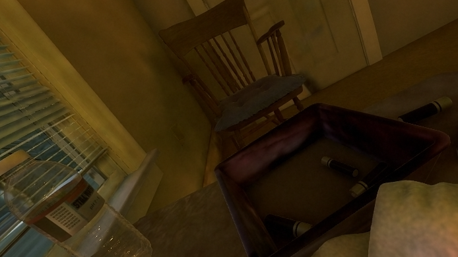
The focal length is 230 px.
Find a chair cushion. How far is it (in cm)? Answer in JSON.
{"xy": [251, 100], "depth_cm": 112.1}
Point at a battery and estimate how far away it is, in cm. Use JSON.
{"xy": [377, 172], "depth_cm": 20.8}
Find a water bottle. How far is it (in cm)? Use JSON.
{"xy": [117, 249], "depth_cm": 26.2}
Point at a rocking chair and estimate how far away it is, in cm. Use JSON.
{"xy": [213, 20], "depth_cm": 129.4}
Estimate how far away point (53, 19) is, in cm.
75.8
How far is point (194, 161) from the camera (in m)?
1.301
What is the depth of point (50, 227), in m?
0.227
